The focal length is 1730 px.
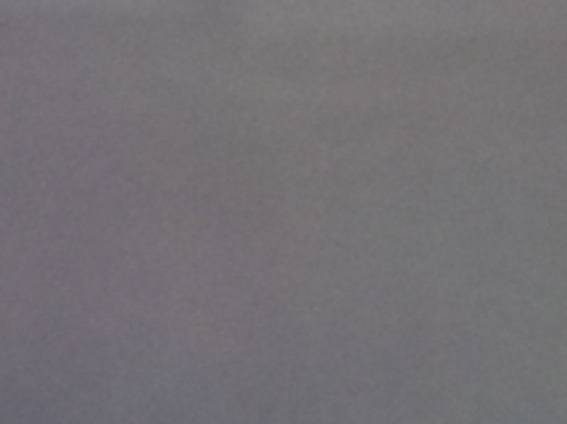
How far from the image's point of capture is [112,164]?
19.1 cm

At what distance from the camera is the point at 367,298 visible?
19.7cm

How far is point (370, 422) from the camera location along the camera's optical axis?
0.20 meters

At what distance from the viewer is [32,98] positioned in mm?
188

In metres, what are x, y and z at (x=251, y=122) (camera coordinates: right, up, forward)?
(-0.004, 0.010, 0.192)

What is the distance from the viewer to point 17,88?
0.19 m

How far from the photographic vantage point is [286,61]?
0.626ft

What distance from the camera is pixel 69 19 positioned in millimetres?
187

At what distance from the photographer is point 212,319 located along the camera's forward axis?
0.20 meters

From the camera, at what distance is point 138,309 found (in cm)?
19.4
